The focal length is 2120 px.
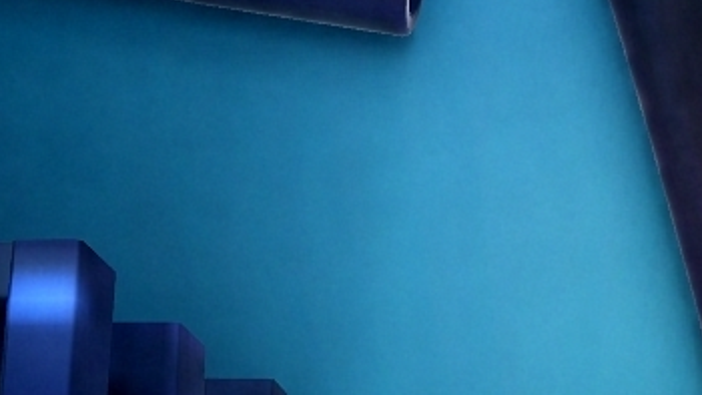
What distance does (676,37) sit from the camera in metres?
0.421

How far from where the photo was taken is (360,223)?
449 millimetres

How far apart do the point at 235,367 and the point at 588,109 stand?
9.2 cm

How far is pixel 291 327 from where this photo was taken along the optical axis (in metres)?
0.446

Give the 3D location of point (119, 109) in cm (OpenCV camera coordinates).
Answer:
(-5.0, -1.9, 46.1)

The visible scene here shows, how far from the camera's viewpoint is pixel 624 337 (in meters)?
0.438

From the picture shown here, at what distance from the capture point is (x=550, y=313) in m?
0.441

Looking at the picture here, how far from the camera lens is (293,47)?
0.460 metres

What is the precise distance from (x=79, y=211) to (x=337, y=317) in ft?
0.199

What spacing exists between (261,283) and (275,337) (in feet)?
0.039

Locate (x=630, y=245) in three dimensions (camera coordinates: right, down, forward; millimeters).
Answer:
(59, 10, 442)

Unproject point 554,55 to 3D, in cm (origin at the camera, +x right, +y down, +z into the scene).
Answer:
(4.4, -3.1, 45.4)

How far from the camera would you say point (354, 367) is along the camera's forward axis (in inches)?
17.41

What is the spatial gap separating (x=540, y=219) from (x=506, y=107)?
0.084ft

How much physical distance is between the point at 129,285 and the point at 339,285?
0.045m

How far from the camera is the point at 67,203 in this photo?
1.499 ft

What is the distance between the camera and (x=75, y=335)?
0.258 metres

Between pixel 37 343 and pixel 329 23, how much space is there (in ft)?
0.654
